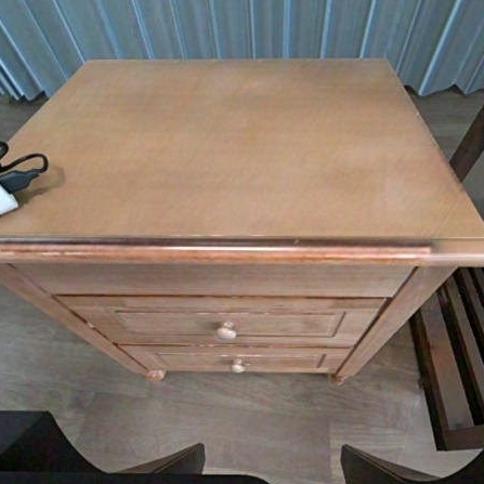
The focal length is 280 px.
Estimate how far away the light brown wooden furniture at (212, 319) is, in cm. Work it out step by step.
Real span ≈ 38.4 cm
Edge pixels: (84, 318), (370, 321)
Span in pixels = √((370 − 84)² + (321 − 318)²) = 286 px
Distance from the camera = focal length × real span ÷ span in pixels = 280 × 38.4 ÷ 286 = 37.6 cm
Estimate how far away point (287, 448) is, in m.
0.595
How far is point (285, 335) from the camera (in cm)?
41.3
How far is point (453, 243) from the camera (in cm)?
23.2
